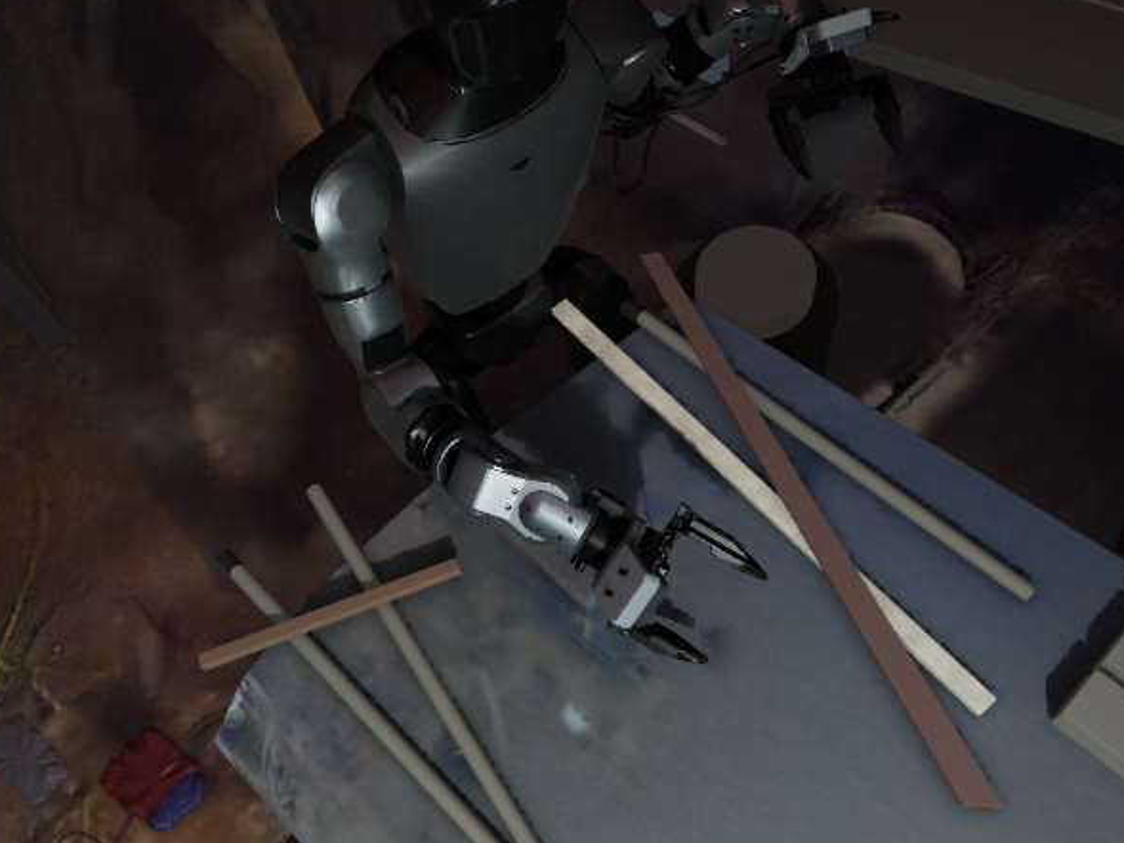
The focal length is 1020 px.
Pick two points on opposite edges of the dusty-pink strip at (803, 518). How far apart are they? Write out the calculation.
Real span ≈ 60.4 cm
Edges: (641, 255), (982, 806)
Span in the image = √((982 - 641)² + (806 - 255)²) = 648 px
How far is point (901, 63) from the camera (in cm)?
117.8
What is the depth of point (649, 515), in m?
0.959
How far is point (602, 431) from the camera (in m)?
1.005
